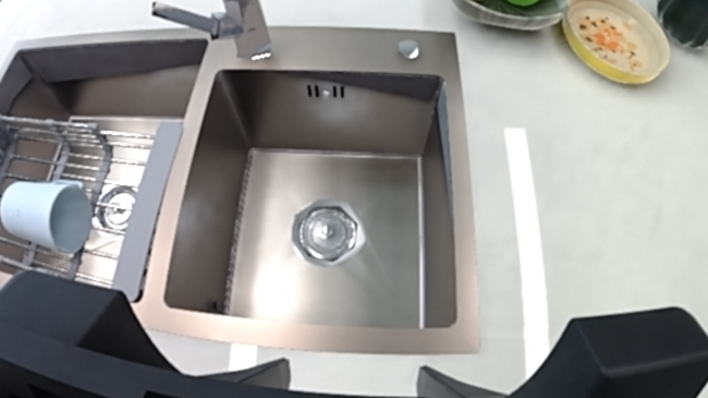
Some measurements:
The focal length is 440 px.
tcp to the spot at pixel (474, 383) along the approach axis, how far around 156 mm
how much do we translate the arm in the plane at right angles to the fingers to target the spot at pixel (474, 383) right 101 mm, down 212 mm
How far am I from the spot at pixel (228, 357), measured at the fingertips? around 288 mm
side-to-side offset of the grey dish rack seen at (123, 279) from fingertips left 260 mm
Is the grey dish rack seen at (123, 279) still farther away than 100 mm along the line the tool tip is pointing? (yes/no) yes
What forward distance along the gripper's pointing direction separates the fingertips from the spot at pixel (202, 204)? around 339 mm
